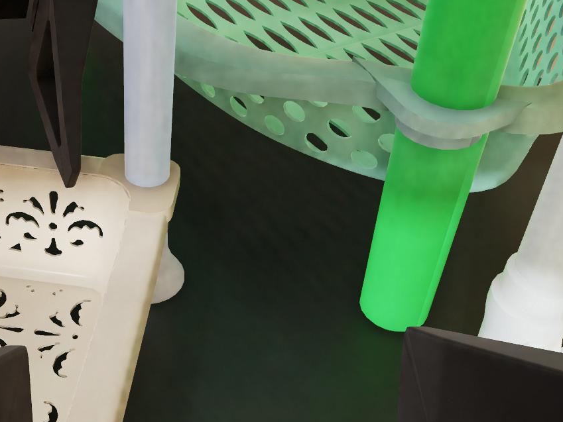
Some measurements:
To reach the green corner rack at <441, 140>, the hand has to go right.
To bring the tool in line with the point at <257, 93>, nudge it right.
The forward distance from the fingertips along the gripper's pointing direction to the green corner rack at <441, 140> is seven inches.
